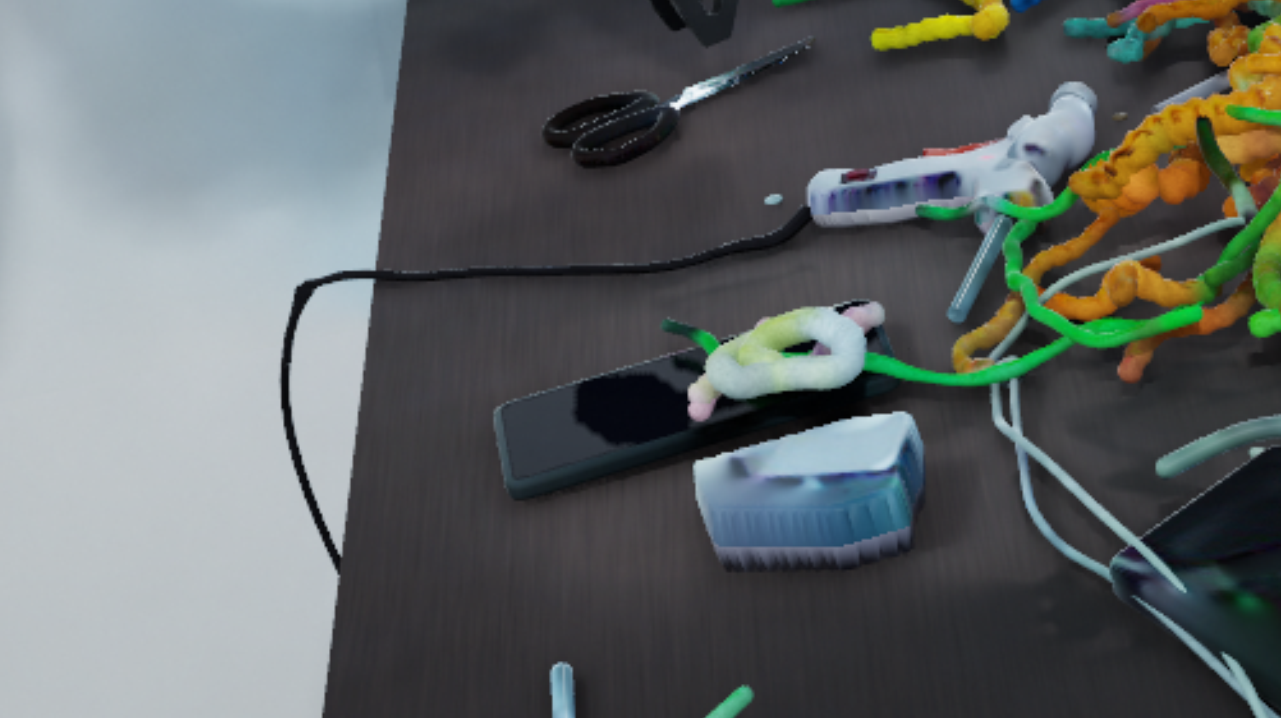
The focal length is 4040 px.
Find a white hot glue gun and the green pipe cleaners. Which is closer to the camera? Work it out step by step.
White hot glue gun: pixel (965, 177), depth: about 169.7 cm
Green pipe cleaners: pixel (1098, 336), depth: about 152.0 cm
Comparison: 152.0 < 169.7
Closer: green pipe cleaners
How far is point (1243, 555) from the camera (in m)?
1.382
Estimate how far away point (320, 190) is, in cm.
240.1
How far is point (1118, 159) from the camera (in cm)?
161.0
